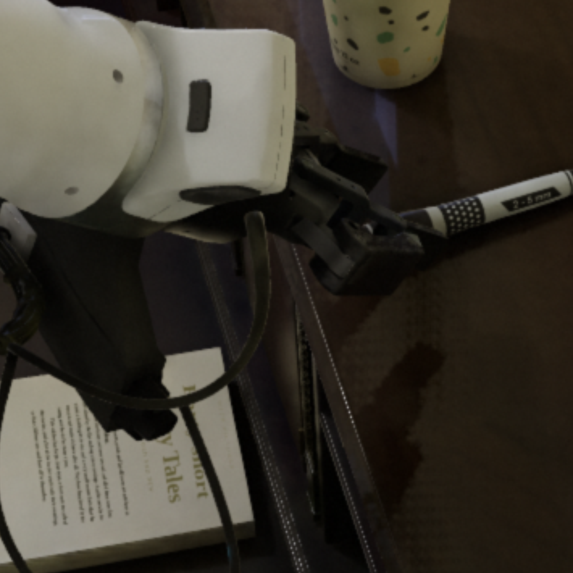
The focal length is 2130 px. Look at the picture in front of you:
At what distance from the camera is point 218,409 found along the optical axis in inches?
51.45

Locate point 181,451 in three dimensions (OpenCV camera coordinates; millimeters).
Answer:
(-63, 99, 1289)

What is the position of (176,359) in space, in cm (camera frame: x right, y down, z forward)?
(-6.8, 4.5, 132.5)

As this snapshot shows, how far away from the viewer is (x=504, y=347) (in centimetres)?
103.3

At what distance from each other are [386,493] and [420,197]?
7.29 inches

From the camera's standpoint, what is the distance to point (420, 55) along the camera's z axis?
1.135 meters

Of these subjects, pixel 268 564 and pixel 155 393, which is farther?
pixel 268 564

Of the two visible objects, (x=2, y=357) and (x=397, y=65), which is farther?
(x=2, y=357)

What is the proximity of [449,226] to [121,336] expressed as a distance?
23.8cm

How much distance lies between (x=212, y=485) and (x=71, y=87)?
17.9cm

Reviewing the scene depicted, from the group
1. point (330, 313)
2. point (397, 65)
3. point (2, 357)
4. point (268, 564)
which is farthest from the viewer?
point (2, 357)

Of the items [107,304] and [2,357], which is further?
[2,357]

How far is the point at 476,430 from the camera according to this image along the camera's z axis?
3.286 ft

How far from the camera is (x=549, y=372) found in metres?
1.022

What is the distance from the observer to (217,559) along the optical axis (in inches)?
49.75

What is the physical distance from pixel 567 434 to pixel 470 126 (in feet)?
0.678

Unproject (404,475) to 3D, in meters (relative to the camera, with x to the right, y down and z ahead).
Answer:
(0.054, 0.087, 0.987)

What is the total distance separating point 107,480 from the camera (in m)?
1.278

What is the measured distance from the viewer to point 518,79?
1.152 meters

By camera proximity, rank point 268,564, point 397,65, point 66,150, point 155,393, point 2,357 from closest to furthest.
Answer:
point 66,150 < point 155,393 < point 397,65 < point 268,564 < point 2,357

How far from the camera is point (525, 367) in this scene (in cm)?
102.4

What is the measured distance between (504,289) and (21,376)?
0.414 metres

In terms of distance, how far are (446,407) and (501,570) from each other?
0.093 metres
